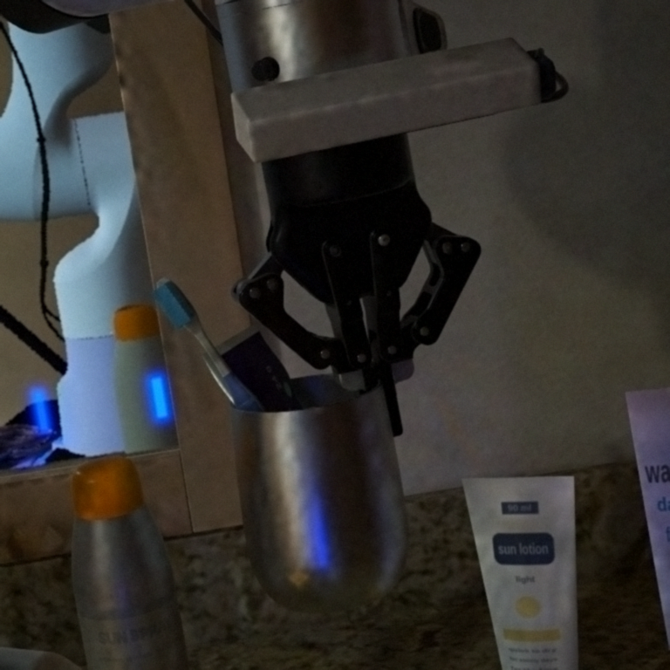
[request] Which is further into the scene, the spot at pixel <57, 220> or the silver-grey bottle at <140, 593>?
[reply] The spot at pixel <57, 220>.
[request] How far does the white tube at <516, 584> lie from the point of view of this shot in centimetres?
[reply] Roughly 82.1 cm from the viewpoint.
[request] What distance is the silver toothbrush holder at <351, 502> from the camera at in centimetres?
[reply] Approximately 78.0 cm.
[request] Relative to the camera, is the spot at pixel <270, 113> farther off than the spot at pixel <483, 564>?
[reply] no
